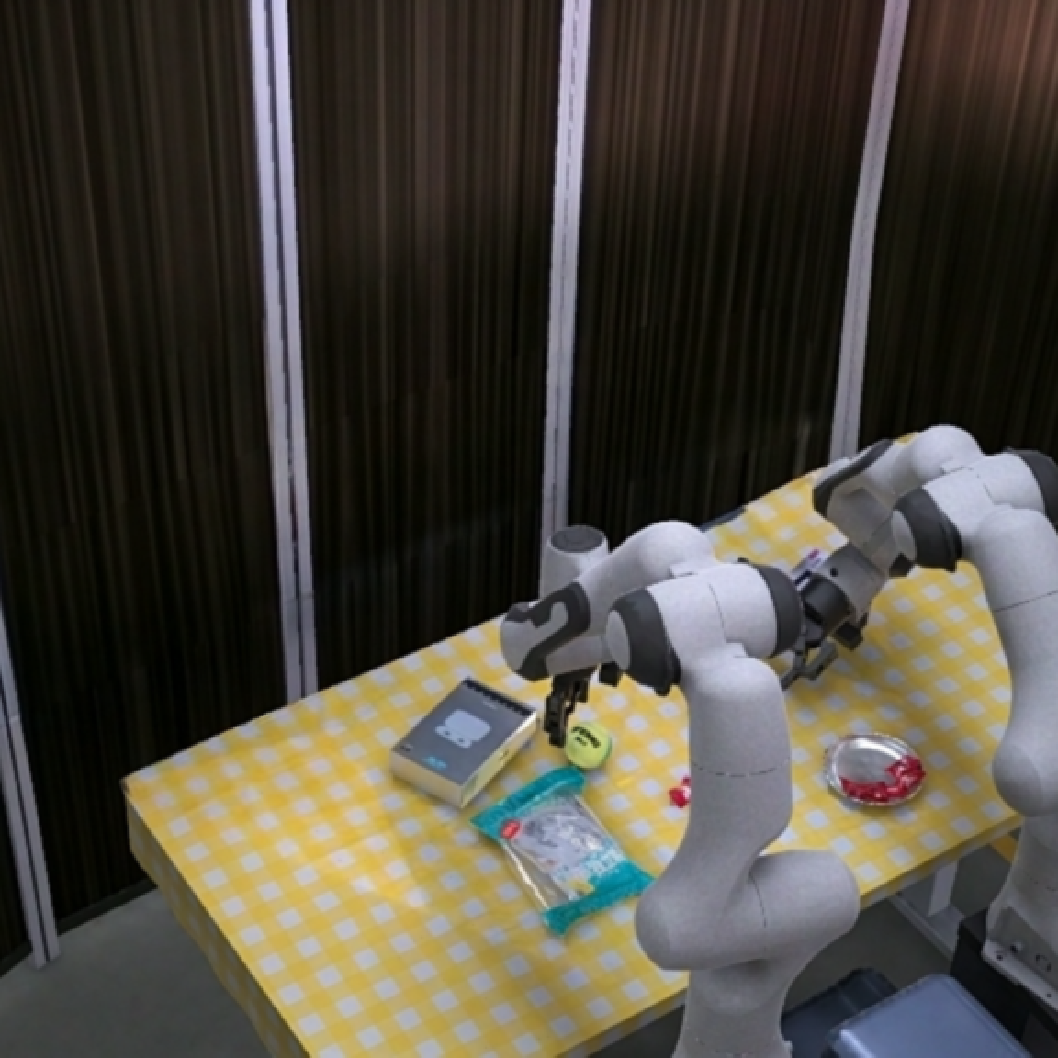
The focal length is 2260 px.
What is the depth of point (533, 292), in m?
3.58
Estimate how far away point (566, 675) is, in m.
3.00
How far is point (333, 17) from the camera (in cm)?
307.8
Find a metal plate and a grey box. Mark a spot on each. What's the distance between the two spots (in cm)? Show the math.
Metal plate: pixel (855, 757), depth ≈ 318.0 cm
Grey box: pixel (478, 735), depth ≈ 316.0 cm
Difference in the image plane ≈ 53.1 cm
Depth difference = 318.0 − 316.0 = 2.0 cm
Distance = √(difference in the image plane² + depth difference²) = √(53.1² + 2.0²) = 53.1 cm
